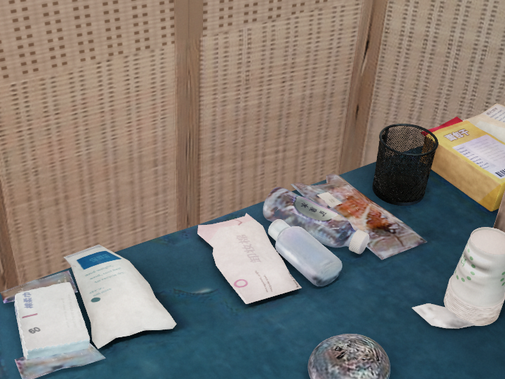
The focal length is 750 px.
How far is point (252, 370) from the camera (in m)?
0.92
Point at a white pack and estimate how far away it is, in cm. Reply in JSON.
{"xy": [47, 327], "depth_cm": 91.7}
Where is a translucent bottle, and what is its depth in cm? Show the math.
Position in the image: (289, 244)
Endpoints: (282, 231), (334, 279)
Apparent size = √((334 - 282)² + (279 - 231)²) = 71 px
True size ≈ 10.0 cm
Depth = focal length · true size / apparent size = 750 · 10.0 / 71 = 105.6 cm
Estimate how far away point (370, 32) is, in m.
1.88
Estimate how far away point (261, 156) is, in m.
1.97
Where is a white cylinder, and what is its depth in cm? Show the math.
Position in the image: (479, 281)
Endpoints: (455, 268), (502, 305)
Apparent size = √((502 - 455)² + (305 - 268)²) = 60 px
True size ≈ 7.5 cm
Depth = focal length · true size / apparent size = 750 · 7.5 / 60 = 93.8 cm
